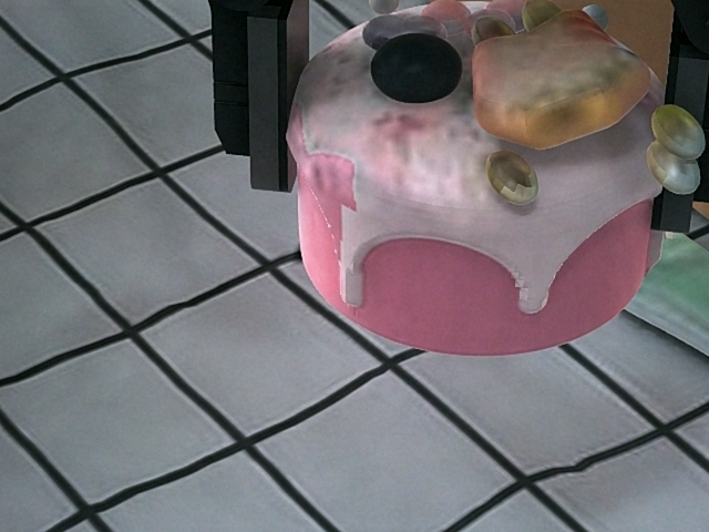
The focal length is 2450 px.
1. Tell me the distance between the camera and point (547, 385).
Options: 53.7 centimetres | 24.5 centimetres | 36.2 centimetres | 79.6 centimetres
53.7 centimetres
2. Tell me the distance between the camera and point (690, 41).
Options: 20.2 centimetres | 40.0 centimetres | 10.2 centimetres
40.0 centimetres
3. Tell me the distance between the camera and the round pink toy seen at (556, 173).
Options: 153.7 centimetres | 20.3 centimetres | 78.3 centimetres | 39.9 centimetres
39.9 centimetres
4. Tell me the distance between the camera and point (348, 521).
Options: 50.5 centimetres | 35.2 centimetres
50.5 centimetres
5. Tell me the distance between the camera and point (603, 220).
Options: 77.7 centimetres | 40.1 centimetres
40.1 centimetres
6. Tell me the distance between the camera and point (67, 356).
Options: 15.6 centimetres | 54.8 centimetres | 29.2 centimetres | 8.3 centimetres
54.8 centimetres
